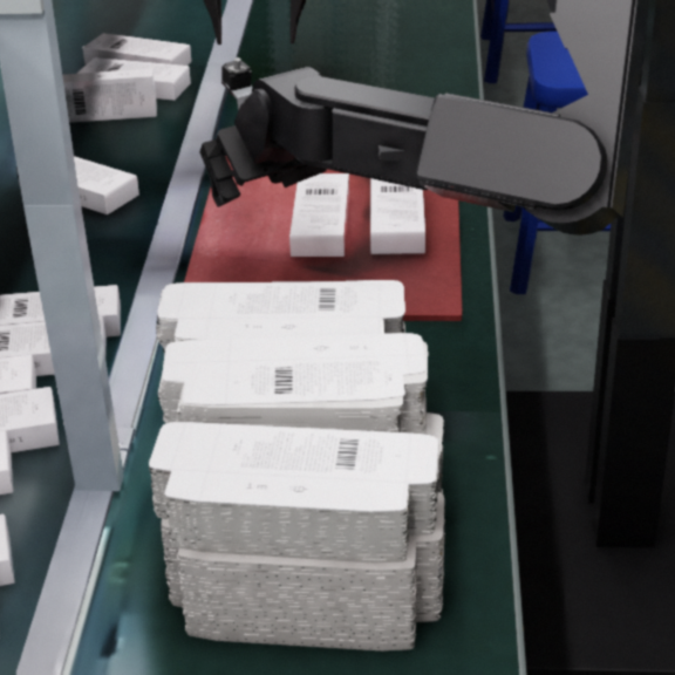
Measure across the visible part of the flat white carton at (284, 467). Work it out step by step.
True size ≈ 22.6 cm
Edge pixels: (150, 460), (435, 475)
Size in the image = √((435 − 150)² + (475 − 460)²) = 285 px
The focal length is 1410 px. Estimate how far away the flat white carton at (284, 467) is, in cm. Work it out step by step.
Distance from the camera = focal length × true size ÷ size in the image = 1410 × 22.6 ÷ 285 = 111.8 cm
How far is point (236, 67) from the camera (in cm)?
151.7
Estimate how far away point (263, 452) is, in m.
1.123
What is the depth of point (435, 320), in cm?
152.6
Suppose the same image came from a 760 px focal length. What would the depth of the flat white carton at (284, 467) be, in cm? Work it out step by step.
Distance from the camera = focal length × true size ÷ size in the image = 760 × 22.6 ÷ 285 = 60.3 cm
